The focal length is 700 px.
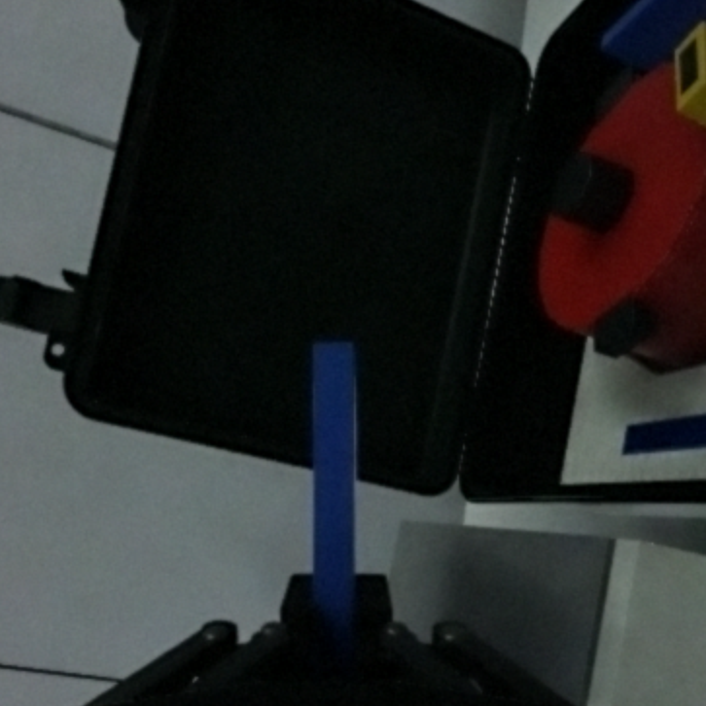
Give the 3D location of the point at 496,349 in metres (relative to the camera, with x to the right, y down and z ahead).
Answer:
(0.083, 0.001, 0.408)

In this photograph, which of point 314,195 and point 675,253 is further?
point 314,195

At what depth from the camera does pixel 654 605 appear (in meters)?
0.15

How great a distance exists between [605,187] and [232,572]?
0.37 m

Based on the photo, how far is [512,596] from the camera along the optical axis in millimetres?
192

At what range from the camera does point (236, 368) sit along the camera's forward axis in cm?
40.3

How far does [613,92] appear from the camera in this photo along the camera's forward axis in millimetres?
368

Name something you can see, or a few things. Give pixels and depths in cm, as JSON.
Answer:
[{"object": "blue plate", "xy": [331, 452], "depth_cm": 13.7}, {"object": "red pot lid", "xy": [607, 205], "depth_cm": 32.2}]

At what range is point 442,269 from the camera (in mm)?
454

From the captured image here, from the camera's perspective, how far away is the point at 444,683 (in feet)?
0.33

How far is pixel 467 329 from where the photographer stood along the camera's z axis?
0.43 m

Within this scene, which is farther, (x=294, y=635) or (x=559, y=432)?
(x=559, y=432)

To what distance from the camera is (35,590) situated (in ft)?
1.55

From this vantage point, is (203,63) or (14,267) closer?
(203,63)

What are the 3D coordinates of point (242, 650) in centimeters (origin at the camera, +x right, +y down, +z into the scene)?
(-1.9, 5.1, 11.1)

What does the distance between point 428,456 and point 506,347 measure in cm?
7.9

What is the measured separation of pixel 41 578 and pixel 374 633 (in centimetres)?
43.5

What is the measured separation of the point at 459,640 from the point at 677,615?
2.82 inches
